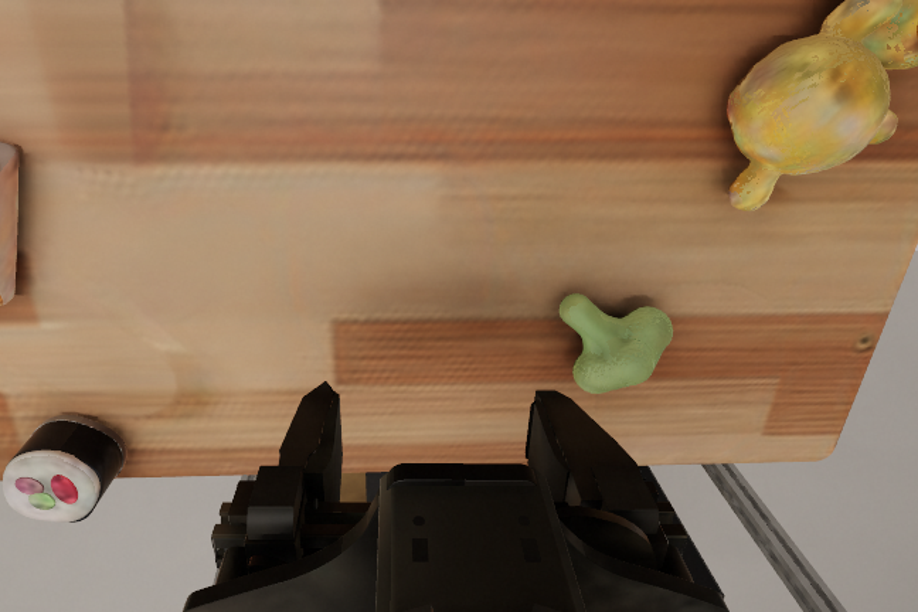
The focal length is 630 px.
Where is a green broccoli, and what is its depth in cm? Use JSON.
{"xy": [619, 340], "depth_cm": 22.7}
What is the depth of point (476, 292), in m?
0.24
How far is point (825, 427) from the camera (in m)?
0.27
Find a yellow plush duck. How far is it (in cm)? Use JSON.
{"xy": [829, 123], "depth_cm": 17.5}
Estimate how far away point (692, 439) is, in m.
0.27
